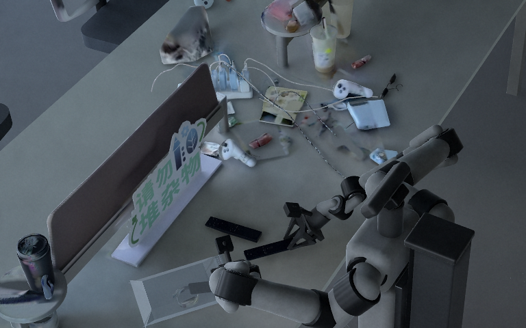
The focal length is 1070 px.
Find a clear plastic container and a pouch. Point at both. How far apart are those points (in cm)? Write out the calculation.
Clear plastic container: at (157, 289), depth ≈ 292.5 cm
Pouch: at (191, 25), depth ≈ 386.5 cm
Gap across the image ≈ 84.8 cm
Depth gap = 386.5 − 292.5 = 94.0 cm
Distance = √(gap across the image² + depth gap²) = √(84.8² + 94.0²) = 126.6 cm
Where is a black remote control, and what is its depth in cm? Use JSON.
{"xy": [266, 251], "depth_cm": 301.9}
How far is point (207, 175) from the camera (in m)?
3.317
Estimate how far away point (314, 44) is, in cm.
362.5
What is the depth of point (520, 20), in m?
4.466
